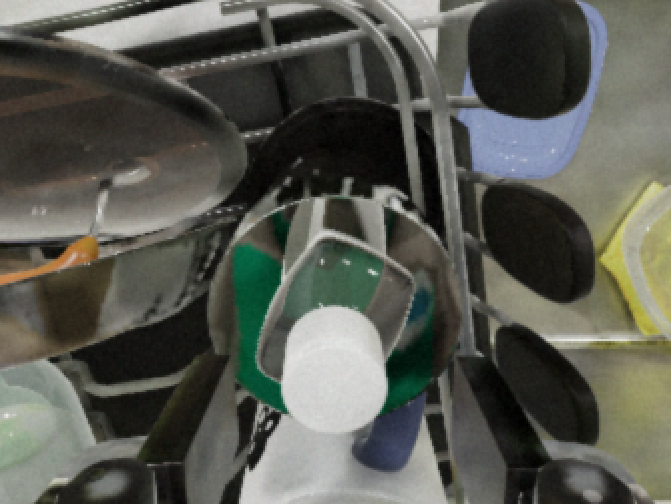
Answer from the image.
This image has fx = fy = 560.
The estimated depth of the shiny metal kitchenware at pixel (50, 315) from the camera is 15.1 cm.
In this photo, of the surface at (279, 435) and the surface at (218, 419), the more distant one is the surface at (279, 435).
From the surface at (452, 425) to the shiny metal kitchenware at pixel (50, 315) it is 10.9 cm.
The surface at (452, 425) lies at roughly 11.5 cm from the camera.
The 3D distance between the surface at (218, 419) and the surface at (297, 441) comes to 11.3 cm.
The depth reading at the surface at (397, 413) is 18.2 cm.
